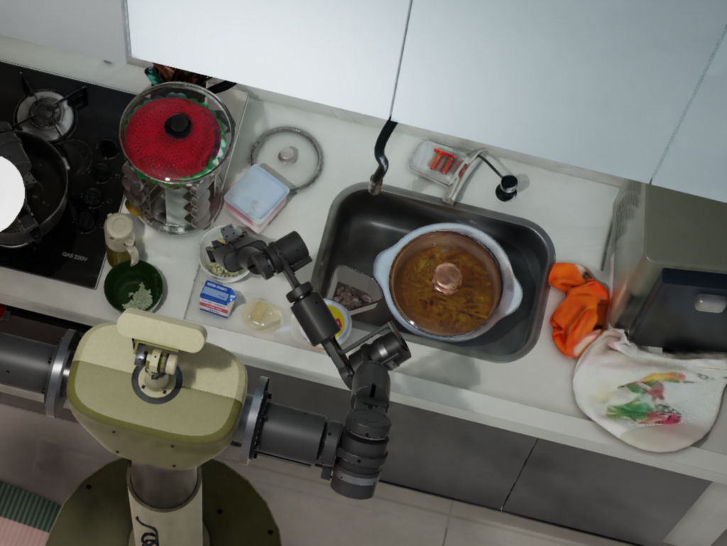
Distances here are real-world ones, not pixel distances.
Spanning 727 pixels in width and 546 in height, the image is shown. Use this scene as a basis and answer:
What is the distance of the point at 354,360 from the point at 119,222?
1.968 feet

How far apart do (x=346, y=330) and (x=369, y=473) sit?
0.668 m

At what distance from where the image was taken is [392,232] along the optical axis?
4677mm

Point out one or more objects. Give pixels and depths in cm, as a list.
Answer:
- large glass lid (153, 124): 423.0 cm
- brown glass lid (447, 303): 449.3 cm
- printed towel (654, 407): 440.1 cm
- orange cloth (586, 300): 446.6 cm

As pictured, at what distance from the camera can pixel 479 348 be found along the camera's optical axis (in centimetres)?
458.9

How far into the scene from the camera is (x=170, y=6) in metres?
3.515

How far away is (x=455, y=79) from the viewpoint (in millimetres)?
3518

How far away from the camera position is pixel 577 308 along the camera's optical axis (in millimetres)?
4460

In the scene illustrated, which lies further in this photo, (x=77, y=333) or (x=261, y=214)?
(x=261, y=214)

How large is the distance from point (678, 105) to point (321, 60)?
0.622m

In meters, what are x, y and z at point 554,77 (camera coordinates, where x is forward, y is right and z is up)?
(3.428, 0.319, 0.326)

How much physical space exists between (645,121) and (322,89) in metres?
0.585

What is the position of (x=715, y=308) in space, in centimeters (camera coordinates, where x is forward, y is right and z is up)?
(414.8, 71.3, -7.1)

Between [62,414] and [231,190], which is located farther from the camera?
[62,414]

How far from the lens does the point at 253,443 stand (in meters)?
3.727

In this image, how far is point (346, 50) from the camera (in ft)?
11.529

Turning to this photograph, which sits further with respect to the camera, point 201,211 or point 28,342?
point 201,211

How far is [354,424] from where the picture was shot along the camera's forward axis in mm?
3729
